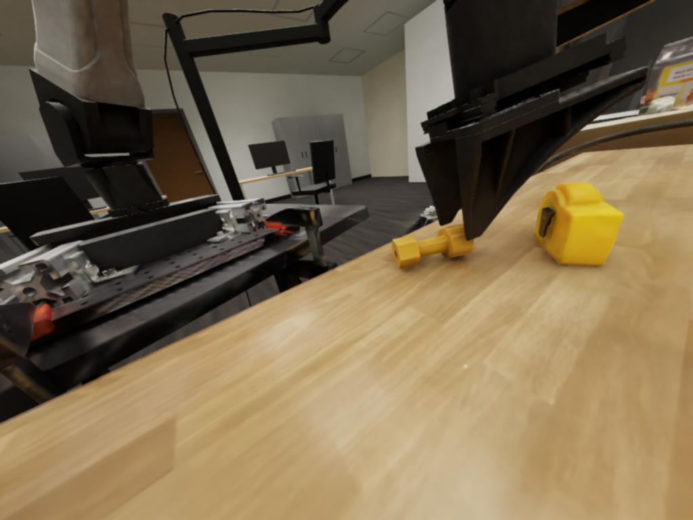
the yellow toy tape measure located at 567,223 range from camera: 6 in
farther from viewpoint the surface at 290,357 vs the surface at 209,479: the surface at 290,357
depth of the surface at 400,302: 6 in
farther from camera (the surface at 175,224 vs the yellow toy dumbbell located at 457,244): the surface at 175,224
